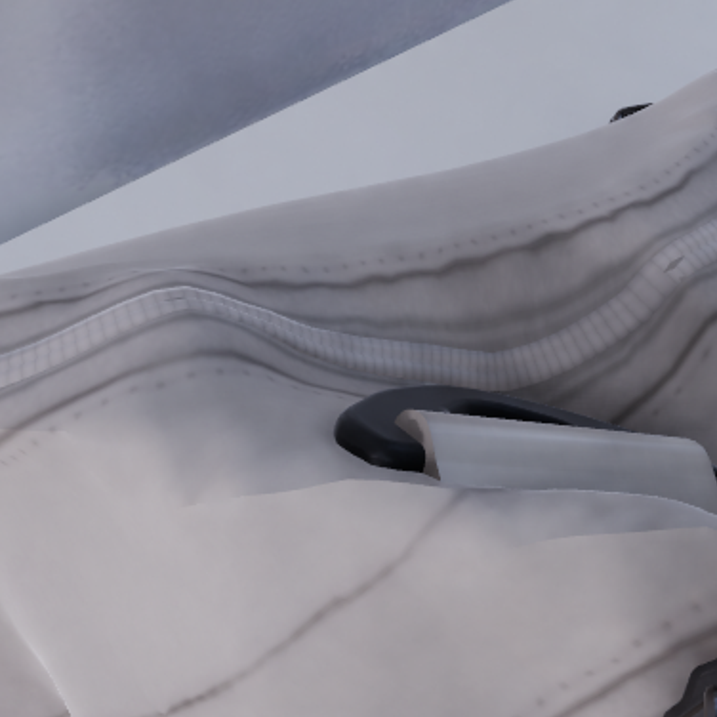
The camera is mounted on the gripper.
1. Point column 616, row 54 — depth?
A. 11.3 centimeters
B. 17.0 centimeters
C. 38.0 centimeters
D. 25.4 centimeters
C.
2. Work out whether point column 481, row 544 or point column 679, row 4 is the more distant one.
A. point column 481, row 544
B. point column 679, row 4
B.
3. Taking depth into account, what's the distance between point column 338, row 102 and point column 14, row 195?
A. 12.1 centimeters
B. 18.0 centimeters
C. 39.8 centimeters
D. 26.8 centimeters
A.
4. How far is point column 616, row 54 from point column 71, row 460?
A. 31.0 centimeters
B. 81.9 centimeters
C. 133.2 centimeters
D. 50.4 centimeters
A.
